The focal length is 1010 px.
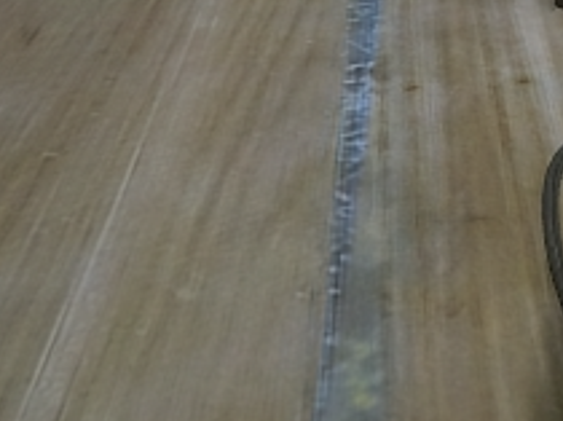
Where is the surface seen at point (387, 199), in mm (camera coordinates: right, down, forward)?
(40, -4, 382)

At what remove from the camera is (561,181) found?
376mm

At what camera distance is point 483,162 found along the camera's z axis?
15.46 inches

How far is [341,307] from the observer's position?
33.9 cm

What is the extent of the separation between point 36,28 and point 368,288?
0.938ft

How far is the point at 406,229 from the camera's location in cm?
36.6

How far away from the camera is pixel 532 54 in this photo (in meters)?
0.455

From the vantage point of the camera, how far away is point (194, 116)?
0.451 meters

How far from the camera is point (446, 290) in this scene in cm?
33.7

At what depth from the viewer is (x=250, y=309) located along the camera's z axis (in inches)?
13.56

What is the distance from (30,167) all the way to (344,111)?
0.133 meters

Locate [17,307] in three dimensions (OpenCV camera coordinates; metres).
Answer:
(-0.089, 0.032, 0.364)

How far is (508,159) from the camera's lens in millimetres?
392

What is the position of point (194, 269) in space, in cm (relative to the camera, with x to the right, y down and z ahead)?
(-3.0, 2.0, 36.6)
